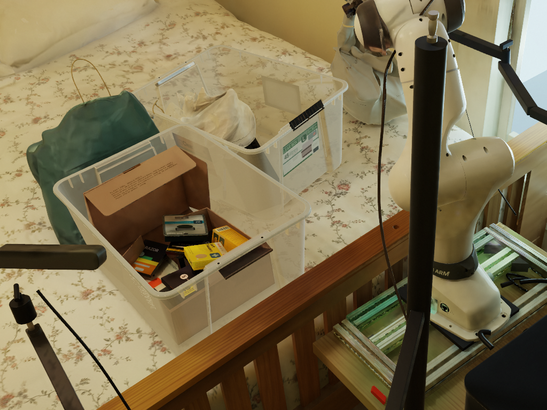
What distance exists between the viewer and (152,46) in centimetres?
266.8

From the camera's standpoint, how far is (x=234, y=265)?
4.460 ft

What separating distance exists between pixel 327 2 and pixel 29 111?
1.171 m

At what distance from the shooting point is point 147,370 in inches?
59.14

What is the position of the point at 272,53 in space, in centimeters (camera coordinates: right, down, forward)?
(-0.3, -54.4, 248.0)

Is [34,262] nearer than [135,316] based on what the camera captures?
Yes

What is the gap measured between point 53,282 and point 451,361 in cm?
97.5

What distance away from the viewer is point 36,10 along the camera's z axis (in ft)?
8.674

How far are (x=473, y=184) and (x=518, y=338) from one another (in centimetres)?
29.5

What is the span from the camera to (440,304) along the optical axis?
4.842 feet

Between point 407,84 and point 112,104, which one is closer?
point 407,84

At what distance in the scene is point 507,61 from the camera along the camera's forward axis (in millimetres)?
1629

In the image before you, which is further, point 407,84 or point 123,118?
point 123,118

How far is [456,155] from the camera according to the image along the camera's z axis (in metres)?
1.304

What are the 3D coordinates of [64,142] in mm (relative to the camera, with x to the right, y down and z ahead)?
(-520, -155, 1716)

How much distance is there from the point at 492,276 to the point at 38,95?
174.0 centimetres

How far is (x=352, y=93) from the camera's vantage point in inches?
77.71

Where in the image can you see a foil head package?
(184,228)
